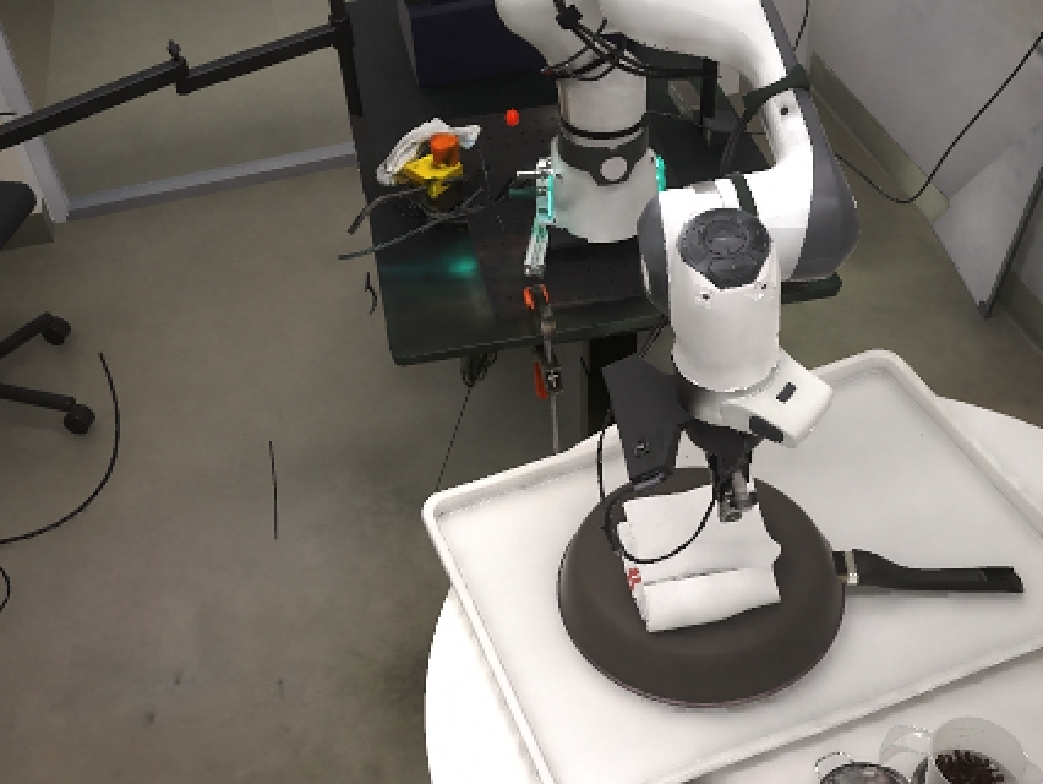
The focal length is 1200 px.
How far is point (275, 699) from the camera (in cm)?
214.4
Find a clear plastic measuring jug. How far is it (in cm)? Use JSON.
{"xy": [897, 741], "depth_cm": 112.7}
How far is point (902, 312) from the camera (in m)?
2.678
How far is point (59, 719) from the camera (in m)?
2.167
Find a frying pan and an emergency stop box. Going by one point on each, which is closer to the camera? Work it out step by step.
Frying pan: at (767, 665), depth ~ 121.3 cm
Emergency stop box: at (444, 160), depth ~ 171.5 cm
Depths: 121.3 < 171.5
Closer: frying pan
